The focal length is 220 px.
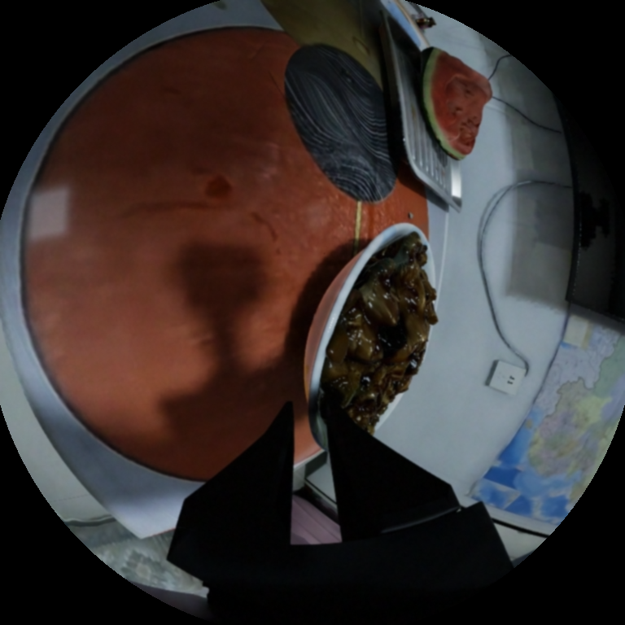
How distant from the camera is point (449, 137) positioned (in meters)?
0.240

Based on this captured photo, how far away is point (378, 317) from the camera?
10.7cm

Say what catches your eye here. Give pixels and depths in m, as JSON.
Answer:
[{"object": "white wall socket", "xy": [506, 379], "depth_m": 0.451}]

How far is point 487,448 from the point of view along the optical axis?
1.629 feet

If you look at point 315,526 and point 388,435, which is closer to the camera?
point 388,435

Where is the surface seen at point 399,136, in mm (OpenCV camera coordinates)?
(93, -190, 177)

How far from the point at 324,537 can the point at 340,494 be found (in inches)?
64.76

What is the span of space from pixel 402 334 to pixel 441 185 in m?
0.383

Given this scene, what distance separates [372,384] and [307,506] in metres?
1.669

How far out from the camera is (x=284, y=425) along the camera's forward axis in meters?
0.077

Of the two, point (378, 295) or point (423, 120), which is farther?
point (423, 120)

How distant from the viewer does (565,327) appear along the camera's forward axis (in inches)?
12.26

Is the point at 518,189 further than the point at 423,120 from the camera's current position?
Yes

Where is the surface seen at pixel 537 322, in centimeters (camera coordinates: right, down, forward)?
(59.7, 2.7, 38.1)

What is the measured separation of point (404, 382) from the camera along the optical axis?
0.493 ft

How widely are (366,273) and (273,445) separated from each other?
88mm

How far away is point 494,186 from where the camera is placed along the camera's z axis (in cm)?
39.7

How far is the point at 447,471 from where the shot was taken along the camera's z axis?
1.996 ft
